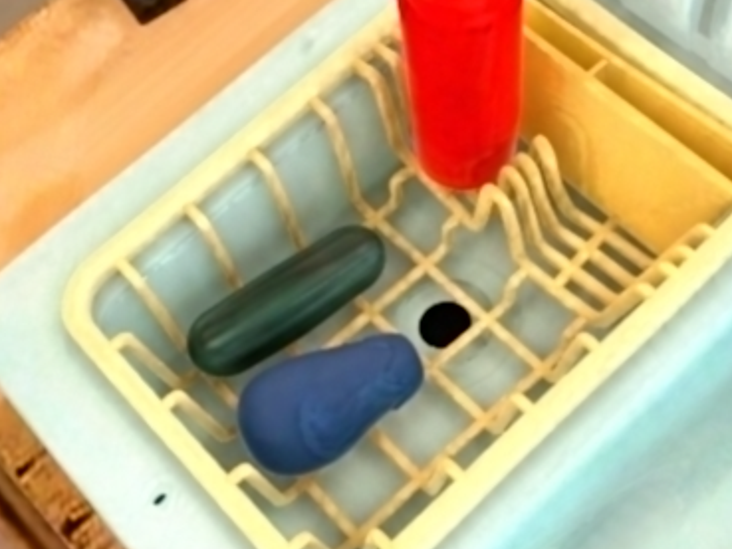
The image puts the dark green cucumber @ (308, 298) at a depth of 0.352 m.
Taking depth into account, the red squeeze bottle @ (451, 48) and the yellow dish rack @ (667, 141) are 0.073 m apart.
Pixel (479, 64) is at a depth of 0.303 m.
